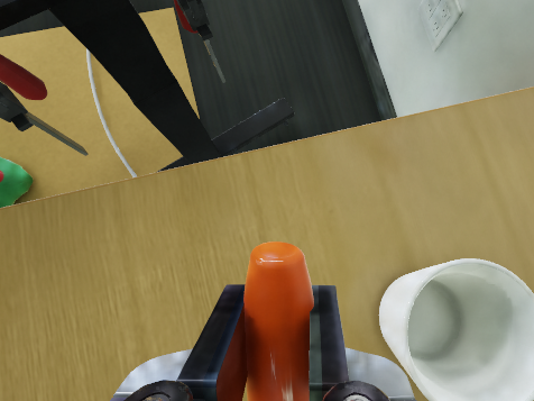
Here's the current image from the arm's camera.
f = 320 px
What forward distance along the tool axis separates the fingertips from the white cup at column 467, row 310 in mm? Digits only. 151
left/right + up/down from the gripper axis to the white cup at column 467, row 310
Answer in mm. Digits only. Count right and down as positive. (138, 98)
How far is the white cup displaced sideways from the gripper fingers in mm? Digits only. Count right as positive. 138
